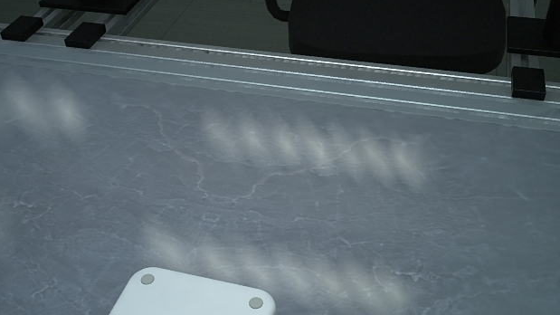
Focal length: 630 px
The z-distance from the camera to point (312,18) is 140.5 cm.
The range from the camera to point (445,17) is 138.7 cm.
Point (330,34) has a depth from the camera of 134.5 cm.
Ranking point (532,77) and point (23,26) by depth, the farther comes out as point (23,26).
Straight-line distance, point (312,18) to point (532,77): 80.0 cm.
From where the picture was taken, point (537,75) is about 66.3 cm away.
